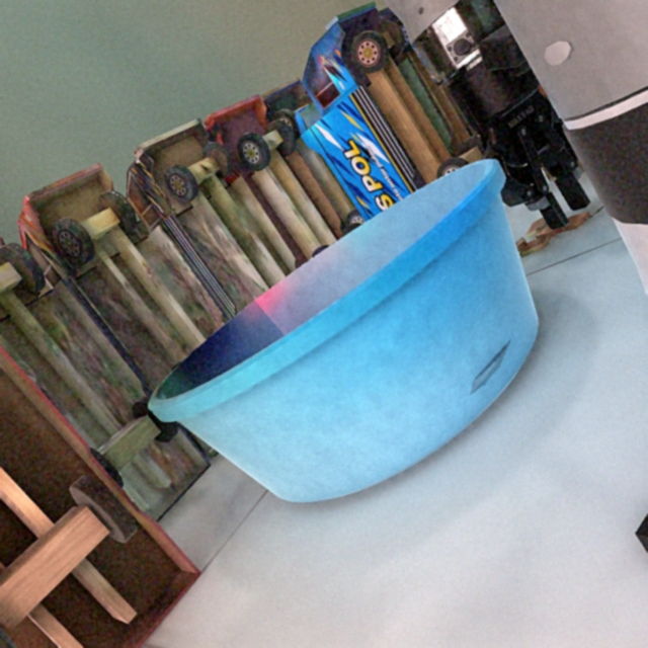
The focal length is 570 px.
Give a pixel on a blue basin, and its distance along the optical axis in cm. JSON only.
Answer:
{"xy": [321, 366], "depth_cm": 31.7}

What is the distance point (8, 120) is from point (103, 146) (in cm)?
31.3

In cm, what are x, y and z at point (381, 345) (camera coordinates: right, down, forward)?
(3.2, 1.2, 31.8)

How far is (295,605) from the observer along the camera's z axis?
311 mm

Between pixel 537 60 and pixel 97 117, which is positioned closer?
pixel 537 60

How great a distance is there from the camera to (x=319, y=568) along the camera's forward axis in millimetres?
328

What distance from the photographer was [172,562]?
0.43 m

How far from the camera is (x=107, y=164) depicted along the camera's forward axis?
81.32 inches

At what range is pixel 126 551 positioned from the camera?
0.41 m

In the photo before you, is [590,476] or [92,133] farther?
[92,133]

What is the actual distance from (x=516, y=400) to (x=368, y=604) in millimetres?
154

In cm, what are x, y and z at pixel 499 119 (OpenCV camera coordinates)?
(16.5, -19.1, 53.0)

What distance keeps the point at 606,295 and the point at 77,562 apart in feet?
1.28

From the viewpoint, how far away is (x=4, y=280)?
1.748ft

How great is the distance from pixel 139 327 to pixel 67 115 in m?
1.70

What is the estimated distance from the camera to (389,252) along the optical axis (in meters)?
0.58

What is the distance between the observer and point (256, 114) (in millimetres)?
850
